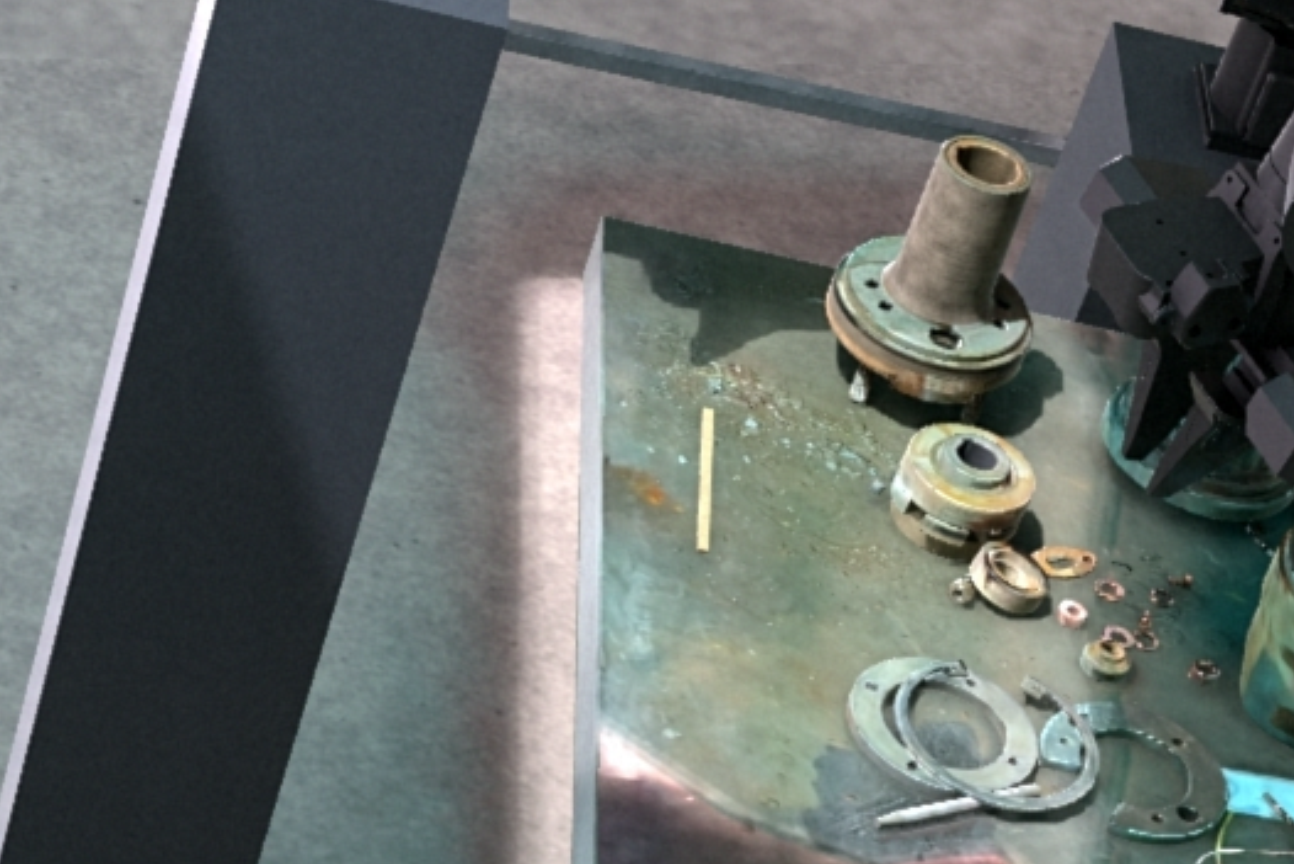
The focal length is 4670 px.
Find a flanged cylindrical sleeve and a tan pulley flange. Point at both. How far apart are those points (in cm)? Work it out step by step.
Flanged cylindrical sleeve: pixel (931, 343), depth ≈ 206.4 cm
Tan pulley flange: pixel (990, 496), depth ≈ 201.3 cm
Offset in the image plane ≈ 7.1 cm
Depth offset = 206.4 - 201.3 = 5.1 cm
Total distance = √(offset in the image plane² + depth offset²) = √(7.1² + 5.1²) = 8.7 cm
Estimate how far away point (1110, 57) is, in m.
2.412
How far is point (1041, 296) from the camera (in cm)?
245.0
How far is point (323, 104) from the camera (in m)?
2.289
